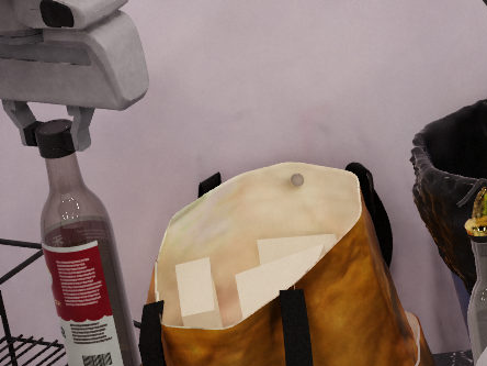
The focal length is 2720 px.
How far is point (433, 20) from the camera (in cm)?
271.9
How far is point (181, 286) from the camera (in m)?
2.650
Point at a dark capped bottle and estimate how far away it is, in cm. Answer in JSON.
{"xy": [97, 284], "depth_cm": 234.7}
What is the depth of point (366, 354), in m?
2.649
